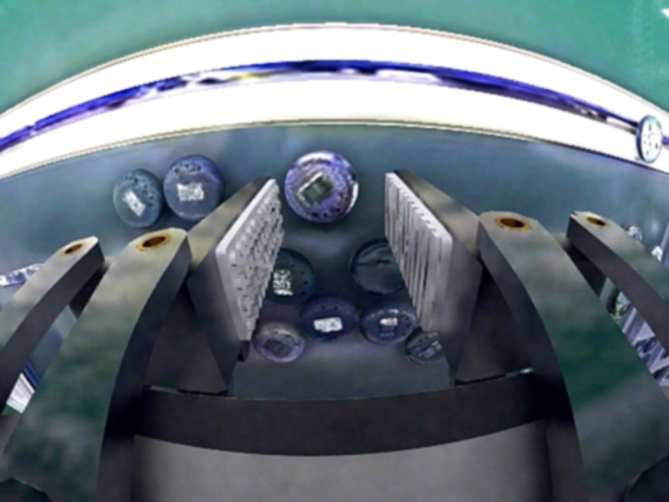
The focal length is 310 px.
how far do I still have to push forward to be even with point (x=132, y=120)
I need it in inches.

approx. 0.8 in

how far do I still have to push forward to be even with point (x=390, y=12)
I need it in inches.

approx. 0.9 in

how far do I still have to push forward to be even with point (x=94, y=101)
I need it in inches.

approx. 1.0 in

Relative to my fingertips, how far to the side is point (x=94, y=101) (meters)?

left by 0.114 m

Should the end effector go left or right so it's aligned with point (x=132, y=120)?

left

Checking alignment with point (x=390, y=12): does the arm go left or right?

right

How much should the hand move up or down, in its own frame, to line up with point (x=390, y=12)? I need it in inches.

up by 2.9 in

